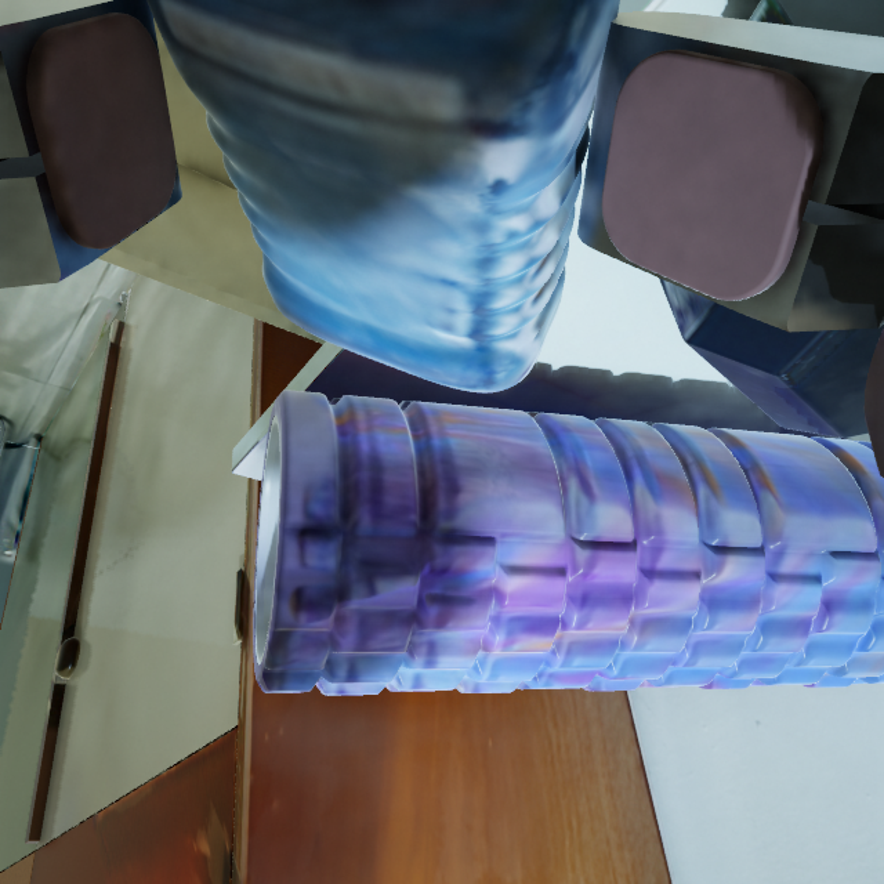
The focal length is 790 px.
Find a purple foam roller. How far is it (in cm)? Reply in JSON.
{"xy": [528, 571], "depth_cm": 32.0}
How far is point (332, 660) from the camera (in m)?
0.32
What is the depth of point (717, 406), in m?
0.42
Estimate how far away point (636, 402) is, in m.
0.41
